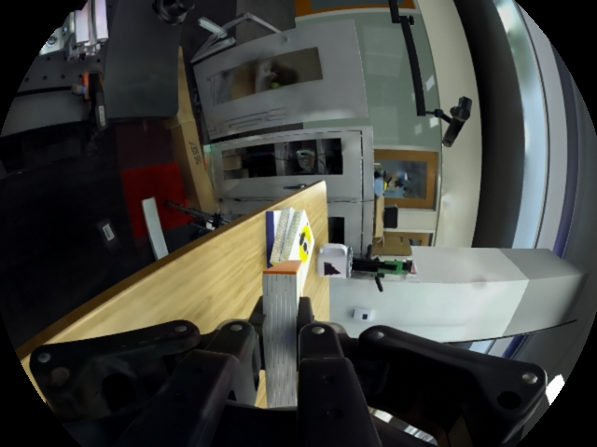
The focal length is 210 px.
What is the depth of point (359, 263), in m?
0.954
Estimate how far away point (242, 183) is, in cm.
127.1
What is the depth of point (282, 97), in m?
1.043
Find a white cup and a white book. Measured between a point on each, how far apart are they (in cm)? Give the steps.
White cup: pixel (328, 260), depth ≈ 54.9 cm
White book: pixel (272, 220), depth ≈ 29.5 cm
Difference in the image plane ≈ 15.2 cm
Depth difference = 54.9 - 29.5 = 25.4 cm
Distance = sqrt(difference in the image plane^2 + depth difference^2) = sqrt(15.2^2 + 25.4^2) = 29.6 cm
